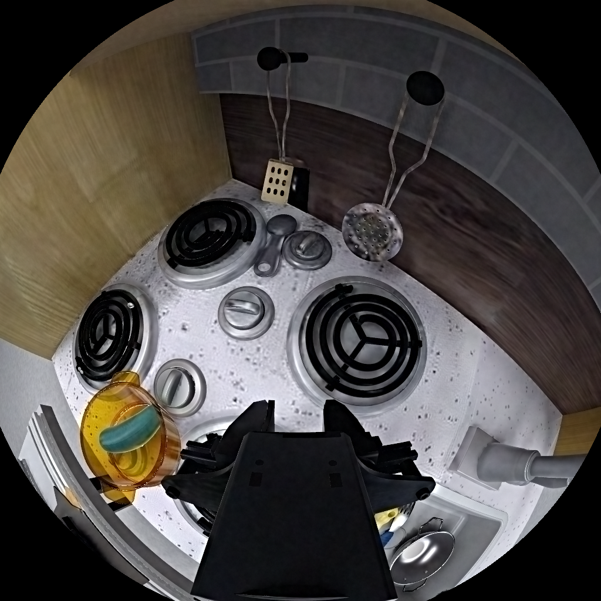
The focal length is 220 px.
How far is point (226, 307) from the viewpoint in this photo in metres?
0.189

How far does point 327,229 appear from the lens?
257 mm

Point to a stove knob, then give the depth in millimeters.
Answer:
[313,244], 231 millimeters

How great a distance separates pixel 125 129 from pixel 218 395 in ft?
0.895

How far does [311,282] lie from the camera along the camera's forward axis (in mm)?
224

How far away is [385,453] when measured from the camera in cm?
7.6

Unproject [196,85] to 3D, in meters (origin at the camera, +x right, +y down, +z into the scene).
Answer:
(-0.116, -0.240, 0.148)

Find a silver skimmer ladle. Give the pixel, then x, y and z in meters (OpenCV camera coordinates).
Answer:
[390,242], at (0.066, -0.043, 0.153)

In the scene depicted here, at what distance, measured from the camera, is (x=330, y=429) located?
0.087 m

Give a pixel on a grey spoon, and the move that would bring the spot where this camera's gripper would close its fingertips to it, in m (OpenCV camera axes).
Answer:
(271, 250), offset (-0.030, -0.118, 0.117)

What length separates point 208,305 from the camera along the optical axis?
8.18 inches

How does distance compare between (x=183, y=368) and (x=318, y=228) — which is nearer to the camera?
(x=183, y=368)

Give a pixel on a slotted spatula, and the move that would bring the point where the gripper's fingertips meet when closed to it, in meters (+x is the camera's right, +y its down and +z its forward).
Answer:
(280, 199), offset (-0.016, -0.153, 0.065)

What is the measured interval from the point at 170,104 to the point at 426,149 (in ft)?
0.820

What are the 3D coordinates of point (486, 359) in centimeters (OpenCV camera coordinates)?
(21.6, 6.8, 19.2)

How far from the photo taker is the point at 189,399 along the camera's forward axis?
0.160 metres

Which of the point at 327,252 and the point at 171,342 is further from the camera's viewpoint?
the point at 327,252

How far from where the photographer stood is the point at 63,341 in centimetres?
17.3

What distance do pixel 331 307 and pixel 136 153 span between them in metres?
0.259

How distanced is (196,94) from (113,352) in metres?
0.293
